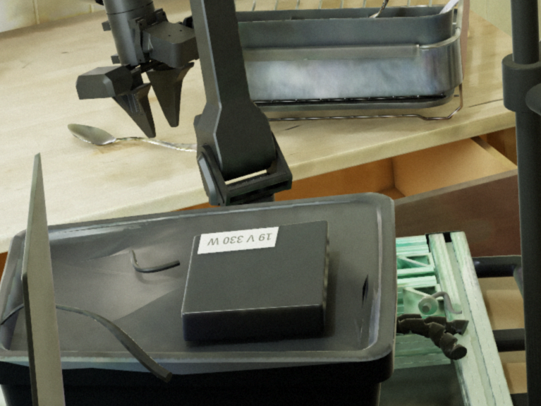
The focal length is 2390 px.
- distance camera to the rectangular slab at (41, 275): 191 centimetres
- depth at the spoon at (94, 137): 303 centimetres
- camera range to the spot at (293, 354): 207 centimetres
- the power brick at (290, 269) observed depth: 216 centimetres
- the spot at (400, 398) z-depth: 239 centimetres
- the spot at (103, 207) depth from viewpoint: 285 centimetres
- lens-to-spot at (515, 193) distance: 293 centimetres
